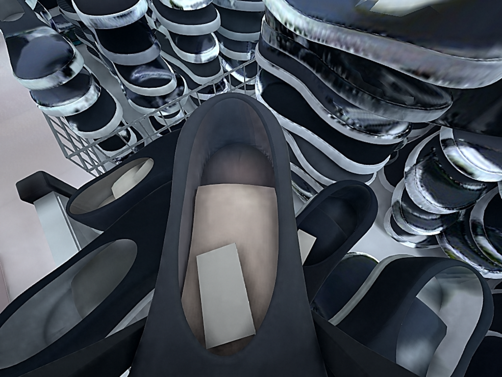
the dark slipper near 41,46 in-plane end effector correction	290 mm to the left, 245 mm up
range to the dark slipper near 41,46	269 mm
